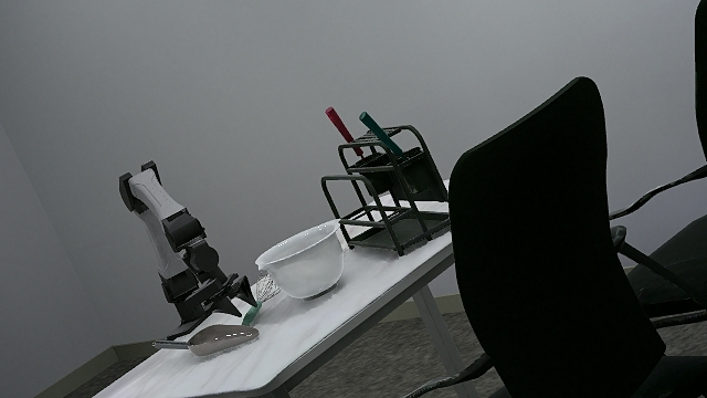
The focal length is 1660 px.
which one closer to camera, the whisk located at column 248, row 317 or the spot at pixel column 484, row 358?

spot at pixel column 484, row 358

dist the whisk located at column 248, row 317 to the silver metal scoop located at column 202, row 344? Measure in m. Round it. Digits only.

0.2

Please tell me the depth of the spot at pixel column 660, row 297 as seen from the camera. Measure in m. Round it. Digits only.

3.7

